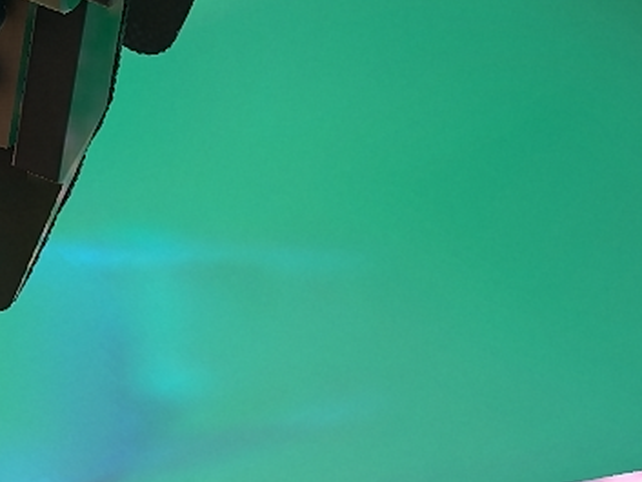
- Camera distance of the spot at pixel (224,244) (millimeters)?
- Around 753 mm
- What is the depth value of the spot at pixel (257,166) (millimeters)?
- Around 768 mm
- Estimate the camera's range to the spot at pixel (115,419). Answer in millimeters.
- Around 721 mm
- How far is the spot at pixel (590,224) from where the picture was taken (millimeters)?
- Around 756 mm
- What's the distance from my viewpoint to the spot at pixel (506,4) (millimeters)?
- Around 801 mm
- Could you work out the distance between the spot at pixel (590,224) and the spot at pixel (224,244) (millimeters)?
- Around 59 mm
